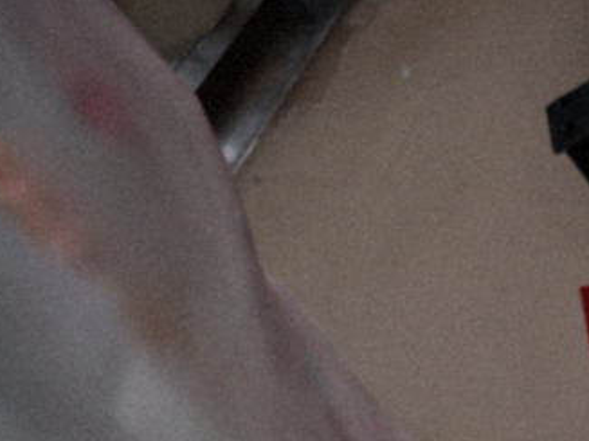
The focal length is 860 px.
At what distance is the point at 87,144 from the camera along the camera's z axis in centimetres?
34.6

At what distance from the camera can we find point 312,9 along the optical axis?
1.176 meters

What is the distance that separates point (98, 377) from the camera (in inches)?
13.50

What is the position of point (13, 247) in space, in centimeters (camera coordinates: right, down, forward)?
(-9.9, 0.9, 31.7)

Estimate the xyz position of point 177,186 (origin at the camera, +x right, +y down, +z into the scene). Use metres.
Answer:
(-0.050, -0.015, 0.378)

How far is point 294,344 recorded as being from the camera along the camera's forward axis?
0.463 meters

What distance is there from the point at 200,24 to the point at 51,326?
75.9 centimetres

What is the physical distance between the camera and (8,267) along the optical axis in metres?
0.315

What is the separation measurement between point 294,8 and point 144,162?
2.830ft

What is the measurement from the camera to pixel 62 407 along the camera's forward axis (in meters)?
0.333

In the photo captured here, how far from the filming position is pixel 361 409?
1.654 feet

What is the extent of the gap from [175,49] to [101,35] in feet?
2.330

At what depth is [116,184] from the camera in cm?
35.5

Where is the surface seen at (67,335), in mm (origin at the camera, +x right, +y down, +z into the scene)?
(-84, 43, 333)

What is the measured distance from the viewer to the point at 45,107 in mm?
333
